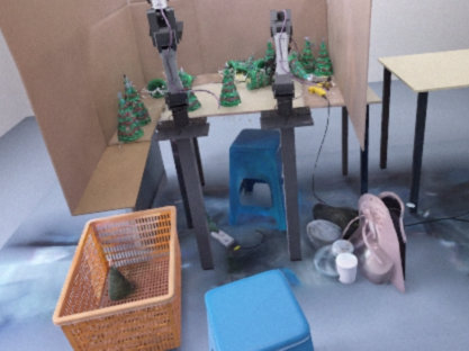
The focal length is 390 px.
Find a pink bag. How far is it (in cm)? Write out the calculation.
Location: (381, 240)
Edges: (371, 282), (375, 195)
Apparent size = √((375 − 371)² + (282 − 195)²) = 87 px
Actual size ≈ 37.0 cm
Distance from the camera = focal length × actual size / apparent size = 390 × 37.0 / 87 = 165.9 cm
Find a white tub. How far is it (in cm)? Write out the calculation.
Location: (350, 261)
Edges: (346, 253), (346, 283)
Apparent size = 283 − 253 = 30 px
Actual size ≈ 12.5 cm
Distance from the camera = focal length × actual size / apparent size = 390 × 12.5 / 30 = 162.5 cm
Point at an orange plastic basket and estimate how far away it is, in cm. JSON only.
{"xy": [170, 299], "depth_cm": 136.4}
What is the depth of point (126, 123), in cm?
152.0
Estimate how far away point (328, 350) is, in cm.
143.8
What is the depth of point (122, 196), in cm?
120.3
